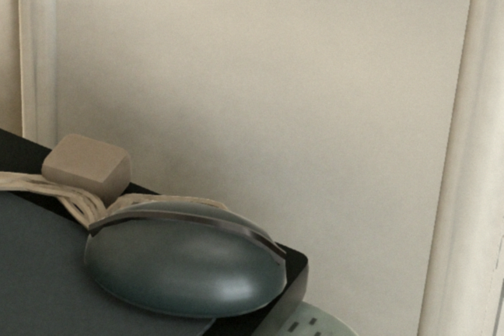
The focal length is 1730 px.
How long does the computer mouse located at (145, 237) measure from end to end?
9.7 cm
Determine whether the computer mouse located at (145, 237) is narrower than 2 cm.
no
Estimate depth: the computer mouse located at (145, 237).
81.5 cm
